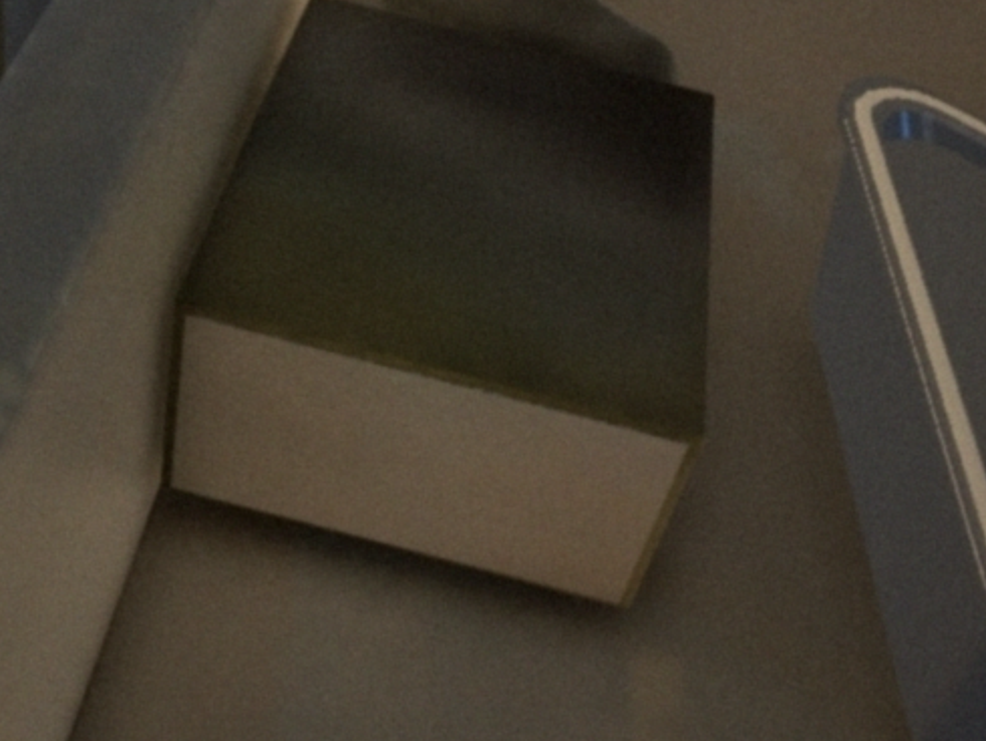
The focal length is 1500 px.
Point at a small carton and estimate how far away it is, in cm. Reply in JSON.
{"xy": [411, 280], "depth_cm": 18.4}
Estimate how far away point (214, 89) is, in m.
0.175
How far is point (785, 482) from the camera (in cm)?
22.6
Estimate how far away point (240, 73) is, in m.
0.194
